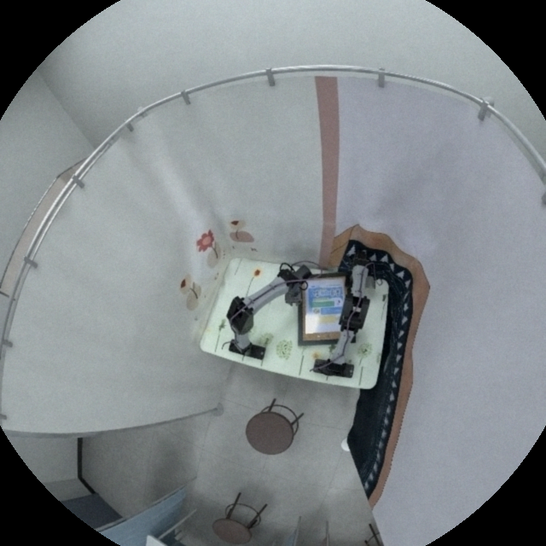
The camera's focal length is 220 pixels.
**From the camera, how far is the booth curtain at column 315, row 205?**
74.1 centimeters

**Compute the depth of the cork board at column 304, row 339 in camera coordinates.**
106.6 centimeters

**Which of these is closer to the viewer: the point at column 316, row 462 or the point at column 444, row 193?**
The point at column 444, row 193

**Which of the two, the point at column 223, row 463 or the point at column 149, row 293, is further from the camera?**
The point at column 223, row 463

